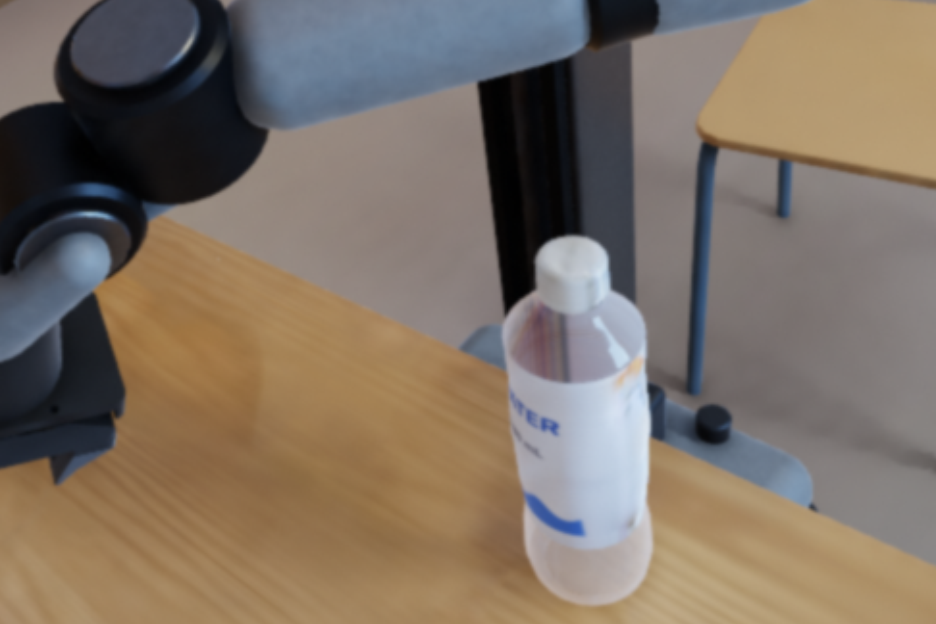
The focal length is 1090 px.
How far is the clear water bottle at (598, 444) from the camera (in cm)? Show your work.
Physical span ≈ 5.8 cm
Opposite edges: (516, 450), (648, 442)
Span in pixels = sqrt((648 - 516)^2 + (450 - 442)^2) = 132 px
Distance = focal length * physical span / span in pixels = 1090 * 5.8 / 132 = 47.9 cm
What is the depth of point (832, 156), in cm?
123.8
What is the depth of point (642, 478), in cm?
49.3
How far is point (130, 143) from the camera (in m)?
0.368
